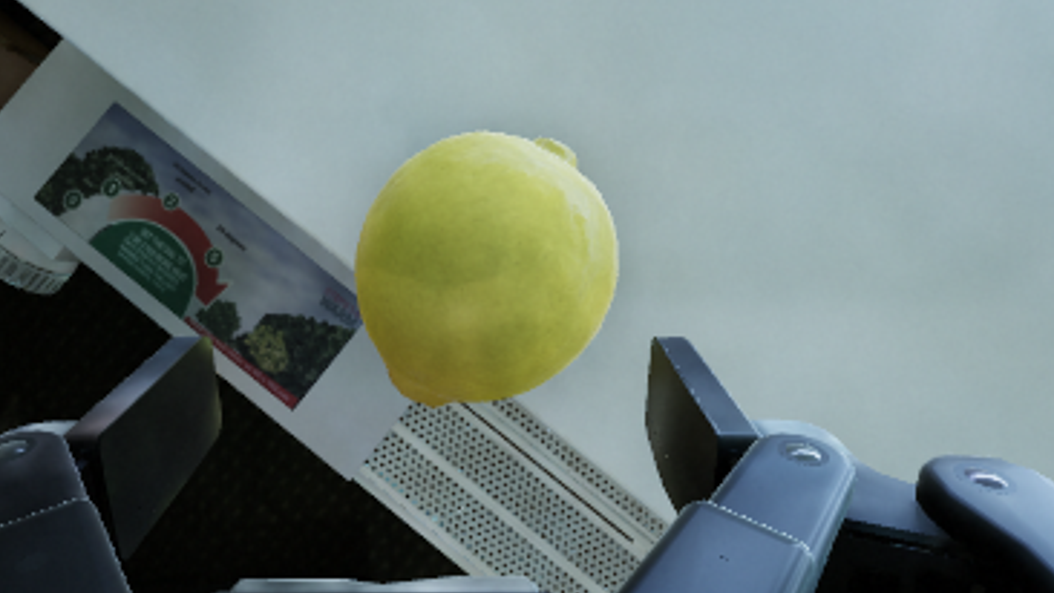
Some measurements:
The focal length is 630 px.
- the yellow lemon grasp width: 6.4 cm
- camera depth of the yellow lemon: 13.6 cm
